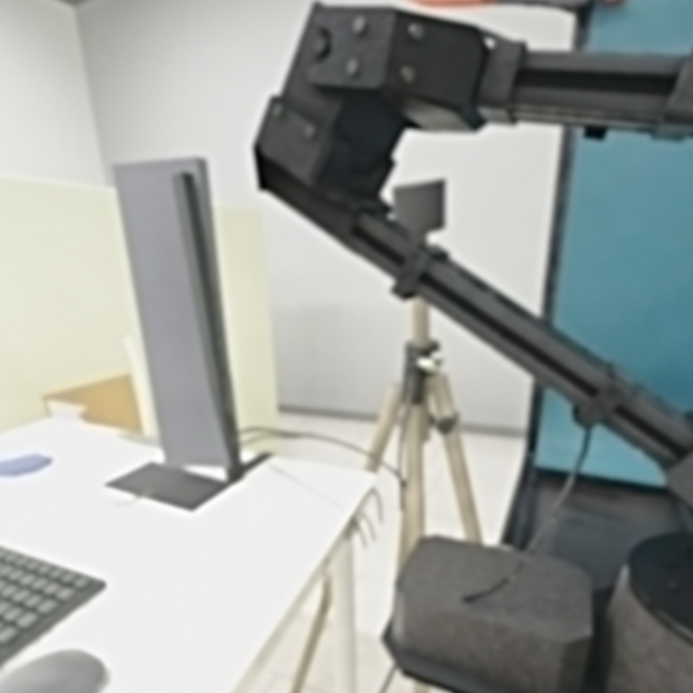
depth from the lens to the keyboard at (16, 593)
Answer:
39 cm.
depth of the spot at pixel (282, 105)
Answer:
25 cm.
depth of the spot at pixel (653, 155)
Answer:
59 cm.
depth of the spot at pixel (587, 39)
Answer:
62 cm.
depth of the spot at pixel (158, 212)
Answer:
62 cm.
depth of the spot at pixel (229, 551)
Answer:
49 cm.
